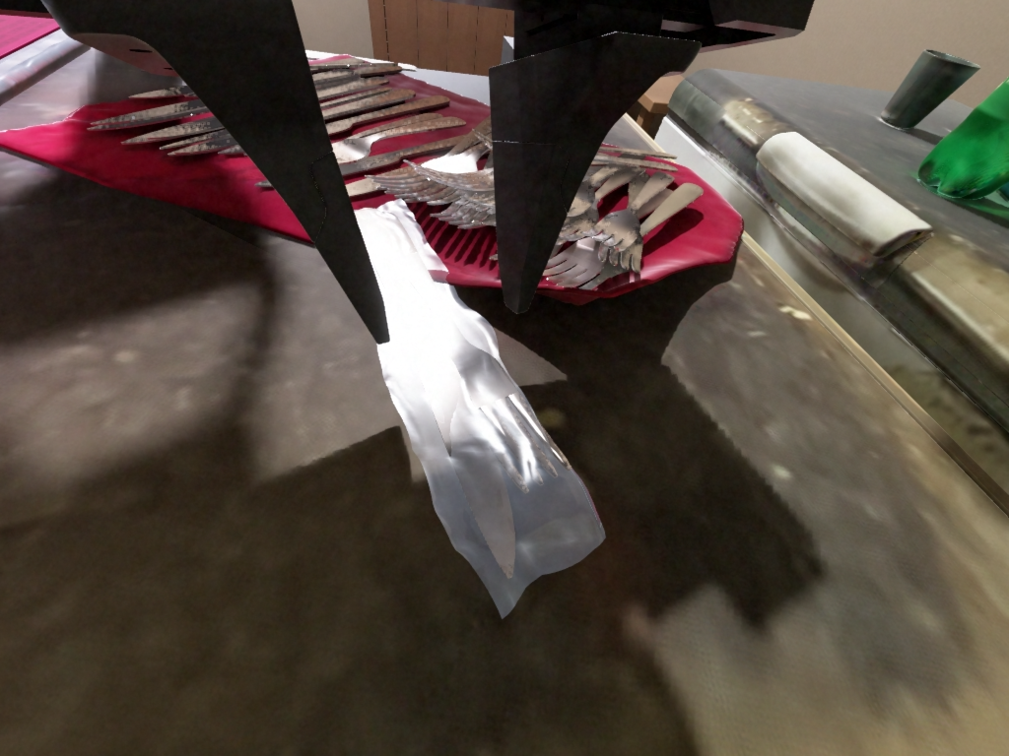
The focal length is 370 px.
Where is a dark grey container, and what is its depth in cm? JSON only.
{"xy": [918, 99], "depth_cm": 46.7}
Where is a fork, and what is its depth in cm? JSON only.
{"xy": [680, 202], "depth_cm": 23.0}
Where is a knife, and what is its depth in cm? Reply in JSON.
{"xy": [367, 102], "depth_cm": 27.2}
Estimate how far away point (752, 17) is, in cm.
8.4
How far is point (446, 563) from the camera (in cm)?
10.2
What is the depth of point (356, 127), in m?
0.256
